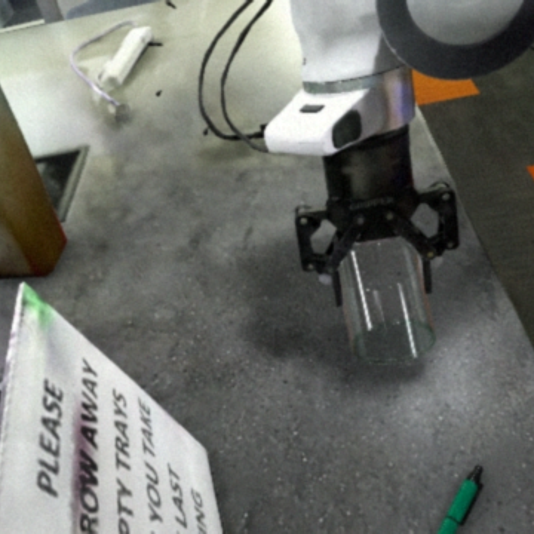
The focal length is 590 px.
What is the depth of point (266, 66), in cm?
116.2
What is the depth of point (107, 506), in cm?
35.5
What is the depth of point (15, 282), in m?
0.813
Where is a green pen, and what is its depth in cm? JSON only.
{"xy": [470, 491], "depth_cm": 46.7}
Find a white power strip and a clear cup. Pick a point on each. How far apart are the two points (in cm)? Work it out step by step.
White power strip: at (126, 63), depth ≈ 126.3 cm
Clear cup: at (390, 321), depth ≈ 51.0 cm
Offset in the image plane ≈ 60.6 cm
Depth offset = 126.3 − 51.0 = 75.3 cm
Total distance = √(offset in the image plane² + depth offset²) = √(60.6² + 75.3²) = 96.7 cm
